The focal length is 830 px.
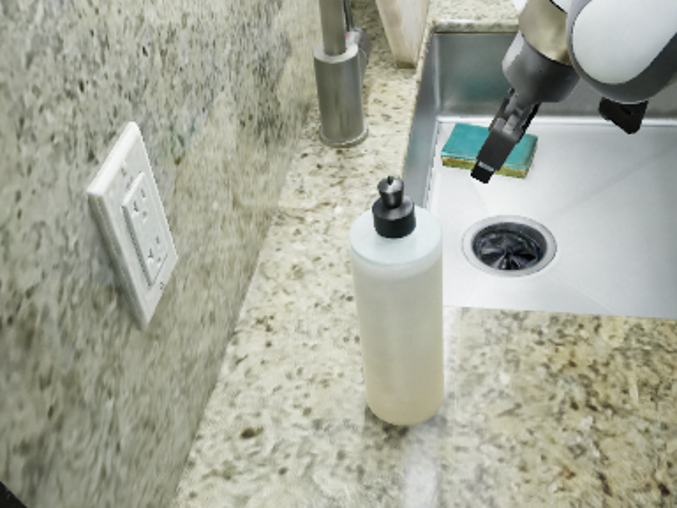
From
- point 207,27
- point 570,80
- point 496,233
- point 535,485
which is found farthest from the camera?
point 496,233

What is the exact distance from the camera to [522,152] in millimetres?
1122

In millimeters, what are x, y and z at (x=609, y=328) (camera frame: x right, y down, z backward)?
(226, 62, -696)

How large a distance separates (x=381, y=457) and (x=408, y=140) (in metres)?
0.412

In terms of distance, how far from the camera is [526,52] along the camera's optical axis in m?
0.777

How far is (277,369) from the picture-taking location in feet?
2.282

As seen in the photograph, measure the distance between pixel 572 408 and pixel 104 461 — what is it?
349mm

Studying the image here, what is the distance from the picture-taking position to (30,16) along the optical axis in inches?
15.67

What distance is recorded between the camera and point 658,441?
612 millimetres

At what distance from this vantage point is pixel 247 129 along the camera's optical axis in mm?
747

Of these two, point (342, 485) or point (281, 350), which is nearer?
point (342, 485)

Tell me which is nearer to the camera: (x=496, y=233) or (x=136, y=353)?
(x=136, y=353)

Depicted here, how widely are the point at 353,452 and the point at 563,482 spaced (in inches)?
6.04

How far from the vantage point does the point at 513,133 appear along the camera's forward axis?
31.54 inches

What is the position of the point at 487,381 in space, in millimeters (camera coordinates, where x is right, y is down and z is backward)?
(119, 102, -667)

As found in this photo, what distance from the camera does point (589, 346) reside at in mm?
684

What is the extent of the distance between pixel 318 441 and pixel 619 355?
253 millimetres
